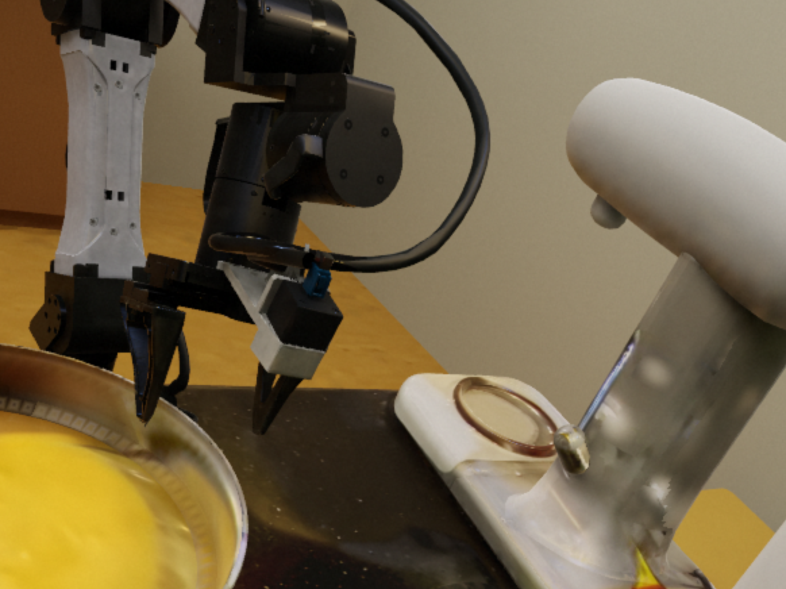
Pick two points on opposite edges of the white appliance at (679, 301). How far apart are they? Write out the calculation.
Actual size ≈ 48.0 cm
Edge pixels: (509, 572), (781, 140)
Size in pixels = √((781 - 509)² + (572 - 140)²) = 510 px
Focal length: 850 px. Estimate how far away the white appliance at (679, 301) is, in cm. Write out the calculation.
Distance from the camera = focal length × actual size / size in pixels = 850 × 48.0 / 510 = 80.0 cm
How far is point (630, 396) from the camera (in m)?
0.833
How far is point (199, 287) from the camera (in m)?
0.544
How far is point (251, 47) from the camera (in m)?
0.500
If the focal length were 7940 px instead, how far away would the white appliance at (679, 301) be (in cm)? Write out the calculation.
Distance from the camera = focal length × actual size / size in pixels = 7940 × 48.0 / 510 = 747.3 cm
